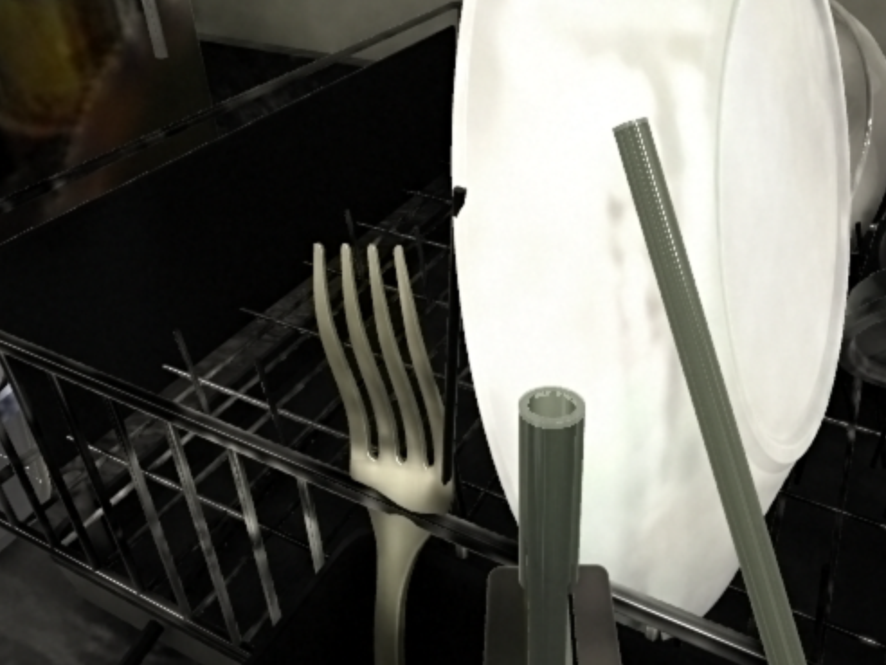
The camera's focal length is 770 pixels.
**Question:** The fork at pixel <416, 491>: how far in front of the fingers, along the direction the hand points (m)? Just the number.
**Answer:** 0.033

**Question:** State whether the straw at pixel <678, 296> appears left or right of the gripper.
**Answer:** right

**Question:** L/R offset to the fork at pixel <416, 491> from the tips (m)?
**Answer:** 0.026 to the left

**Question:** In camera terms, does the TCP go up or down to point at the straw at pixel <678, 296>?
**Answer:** up

